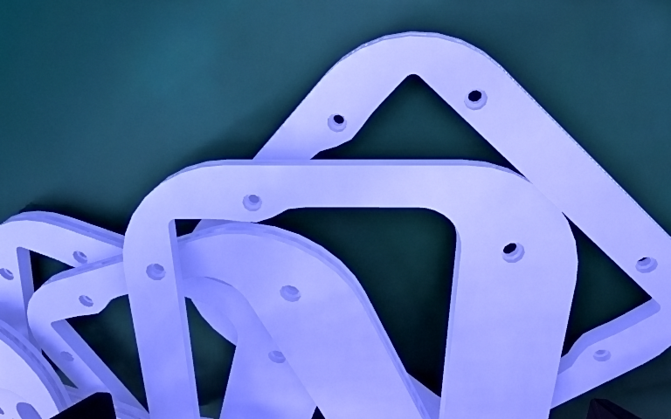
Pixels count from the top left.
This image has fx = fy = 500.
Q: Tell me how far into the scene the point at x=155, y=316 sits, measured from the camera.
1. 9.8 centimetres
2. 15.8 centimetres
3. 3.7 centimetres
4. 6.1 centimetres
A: 1
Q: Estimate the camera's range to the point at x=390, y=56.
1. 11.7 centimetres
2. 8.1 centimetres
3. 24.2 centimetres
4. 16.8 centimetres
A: 2
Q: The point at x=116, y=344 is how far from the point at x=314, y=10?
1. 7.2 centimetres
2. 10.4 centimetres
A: 2
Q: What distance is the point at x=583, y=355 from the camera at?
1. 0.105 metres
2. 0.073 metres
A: 1
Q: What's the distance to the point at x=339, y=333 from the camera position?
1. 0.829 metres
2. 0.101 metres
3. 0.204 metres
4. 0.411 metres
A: 2
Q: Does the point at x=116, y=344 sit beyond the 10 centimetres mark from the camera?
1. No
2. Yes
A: 2
